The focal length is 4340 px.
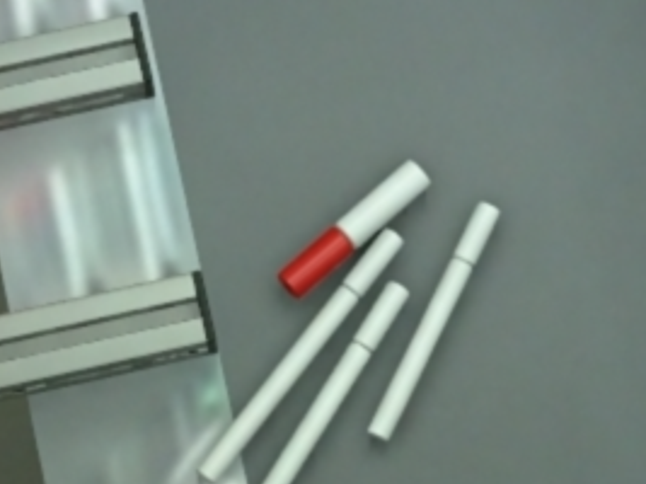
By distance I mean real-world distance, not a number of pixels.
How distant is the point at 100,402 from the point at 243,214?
0.097m

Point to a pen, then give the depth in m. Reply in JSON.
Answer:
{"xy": [337, 393], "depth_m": 1.759}

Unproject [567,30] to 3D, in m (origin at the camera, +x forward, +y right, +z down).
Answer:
(1.800, 0.101, -0.088)

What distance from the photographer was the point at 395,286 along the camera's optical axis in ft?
5.799

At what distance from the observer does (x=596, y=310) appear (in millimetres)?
1776

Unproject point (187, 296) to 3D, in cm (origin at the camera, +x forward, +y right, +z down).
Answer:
(174.7, -5.4, 2.2)

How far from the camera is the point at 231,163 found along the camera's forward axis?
1.789m

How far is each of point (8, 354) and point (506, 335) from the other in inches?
8.00

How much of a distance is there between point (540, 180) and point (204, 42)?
151 mm

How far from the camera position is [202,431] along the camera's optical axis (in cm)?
176.6

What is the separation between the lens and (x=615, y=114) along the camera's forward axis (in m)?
1.793

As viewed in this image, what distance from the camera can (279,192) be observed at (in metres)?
1.787

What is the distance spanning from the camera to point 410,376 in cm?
176.1

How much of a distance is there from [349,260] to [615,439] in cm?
13.1

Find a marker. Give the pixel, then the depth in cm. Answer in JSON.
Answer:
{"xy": [407, 180], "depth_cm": 177.3}

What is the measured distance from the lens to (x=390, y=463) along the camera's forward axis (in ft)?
5.786
